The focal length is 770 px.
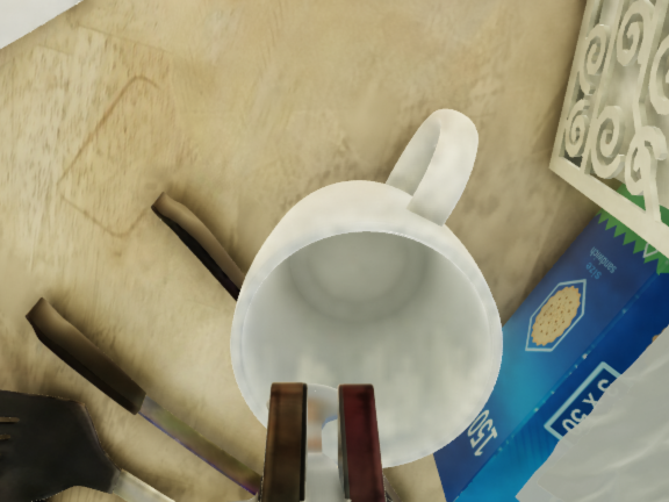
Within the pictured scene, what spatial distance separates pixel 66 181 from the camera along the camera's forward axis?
1.184 feet

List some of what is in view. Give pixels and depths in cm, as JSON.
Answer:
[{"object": "black slotted turner", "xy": [55, 427], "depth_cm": 39.2}, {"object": "white mug", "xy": [393, 270], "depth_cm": 36.9}]

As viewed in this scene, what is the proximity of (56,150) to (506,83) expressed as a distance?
210 millimetres

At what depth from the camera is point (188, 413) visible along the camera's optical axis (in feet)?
1.313

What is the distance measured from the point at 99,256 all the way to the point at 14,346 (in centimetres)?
6.9

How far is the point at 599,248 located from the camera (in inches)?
13.42

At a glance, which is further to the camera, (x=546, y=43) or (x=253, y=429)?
(x=253, y=429)

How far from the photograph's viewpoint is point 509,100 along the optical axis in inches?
13.74

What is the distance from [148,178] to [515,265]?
0.181 meters

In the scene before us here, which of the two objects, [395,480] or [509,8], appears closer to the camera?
[509,8]

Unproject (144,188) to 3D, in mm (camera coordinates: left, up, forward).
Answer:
(90, 30, 362)

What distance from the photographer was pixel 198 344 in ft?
1.272

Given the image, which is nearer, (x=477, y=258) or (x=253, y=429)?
(x=477, y=258)

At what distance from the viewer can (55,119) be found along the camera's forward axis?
352 millimetres

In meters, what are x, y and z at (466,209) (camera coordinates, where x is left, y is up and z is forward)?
(-0.062, 0.020, 0.365)

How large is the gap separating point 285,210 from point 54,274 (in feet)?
0.393

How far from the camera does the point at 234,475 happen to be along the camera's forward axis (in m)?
0.390

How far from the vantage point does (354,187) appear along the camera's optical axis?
30.8cm
